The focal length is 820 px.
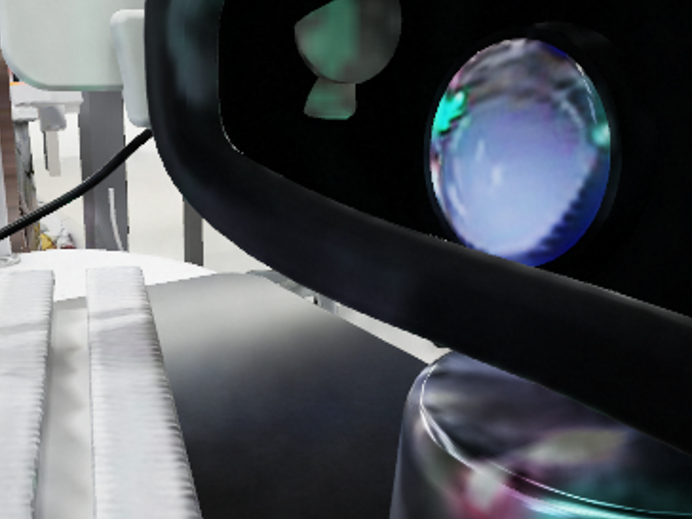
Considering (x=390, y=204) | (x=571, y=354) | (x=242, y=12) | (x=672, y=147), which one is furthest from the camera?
(x=390, y=204)

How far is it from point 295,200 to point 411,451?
0.176 feet

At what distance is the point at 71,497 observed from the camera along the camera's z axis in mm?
147

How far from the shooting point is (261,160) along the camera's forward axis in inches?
7.27

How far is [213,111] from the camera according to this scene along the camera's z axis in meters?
0.157

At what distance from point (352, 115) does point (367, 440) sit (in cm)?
10.3

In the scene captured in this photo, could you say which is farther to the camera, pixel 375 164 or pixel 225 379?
pixel 225 379

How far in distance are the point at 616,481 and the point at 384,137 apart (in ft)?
0.349

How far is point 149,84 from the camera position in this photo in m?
0.162

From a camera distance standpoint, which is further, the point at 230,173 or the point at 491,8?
the point at 491,8

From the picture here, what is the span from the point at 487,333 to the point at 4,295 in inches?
5.13

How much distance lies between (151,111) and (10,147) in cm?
74.8

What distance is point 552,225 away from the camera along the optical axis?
16.1cm

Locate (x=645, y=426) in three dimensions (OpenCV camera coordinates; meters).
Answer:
(0.045, 0.025, 0.121)

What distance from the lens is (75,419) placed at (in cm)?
17.4

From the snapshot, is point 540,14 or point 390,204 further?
point 390,204

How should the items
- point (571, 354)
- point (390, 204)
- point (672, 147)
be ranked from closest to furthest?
point (571, 354) → point (672, 147) → point (390, 204)

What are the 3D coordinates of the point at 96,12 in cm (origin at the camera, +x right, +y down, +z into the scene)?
(-5.1, -5.1, 16.9)

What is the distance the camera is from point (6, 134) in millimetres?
837

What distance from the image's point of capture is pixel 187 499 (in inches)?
4.97

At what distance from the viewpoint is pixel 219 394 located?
0.900 feet

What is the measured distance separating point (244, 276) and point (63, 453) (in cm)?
23.7

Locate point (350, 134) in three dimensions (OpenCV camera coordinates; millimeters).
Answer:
(1, -31, 202)
